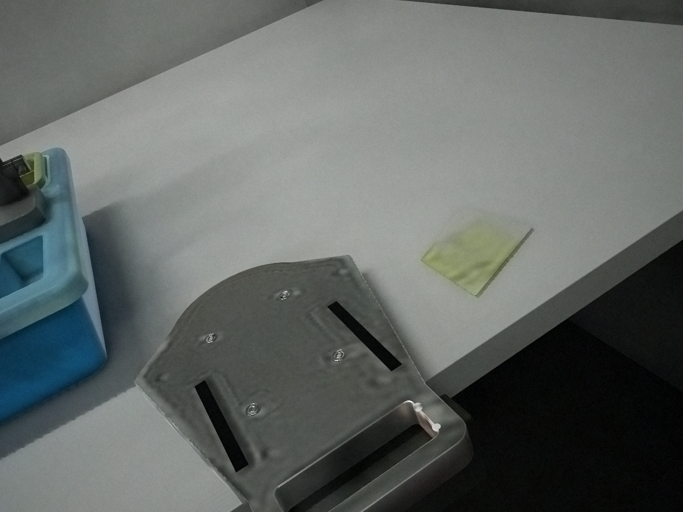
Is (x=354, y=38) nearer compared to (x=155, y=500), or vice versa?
(x=155, y=500)

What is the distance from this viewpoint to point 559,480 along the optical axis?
1030mm

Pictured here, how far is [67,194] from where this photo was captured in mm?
627

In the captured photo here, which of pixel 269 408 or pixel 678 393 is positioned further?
pixel 678 393

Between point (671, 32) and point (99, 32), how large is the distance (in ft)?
3.606

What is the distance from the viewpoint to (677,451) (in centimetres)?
100.7

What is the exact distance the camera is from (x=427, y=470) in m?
0.330

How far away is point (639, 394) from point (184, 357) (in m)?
0.933

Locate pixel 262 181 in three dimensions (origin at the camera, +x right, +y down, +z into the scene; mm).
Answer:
(-95, -89, 747)

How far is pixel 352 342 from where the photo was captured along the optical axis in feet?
1.400

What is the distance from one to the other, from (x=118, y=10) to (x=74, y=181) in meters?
0.539

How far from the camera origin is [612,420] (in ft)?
3.573

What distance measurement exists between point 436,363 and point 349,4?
3.789 feet

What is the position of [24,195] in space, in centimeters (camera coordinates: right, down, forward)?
(-30.6, -5.8, 60.3)

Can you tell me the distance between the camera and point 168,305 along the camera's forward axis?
58.3 cm

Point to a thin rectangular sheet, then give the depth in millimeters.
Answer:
(459, 261), 495 millimeters

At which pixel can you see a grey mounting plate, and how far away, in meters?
[283,408], 0.397 meters

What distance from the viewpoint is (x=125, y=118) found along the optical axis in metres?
1.180

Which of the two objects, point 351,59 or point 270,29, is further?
point 270,29

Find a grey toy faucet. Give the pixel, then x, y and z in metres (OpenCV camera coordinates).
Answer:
(2, 221), at (-0.305, -0.032, 0.563)
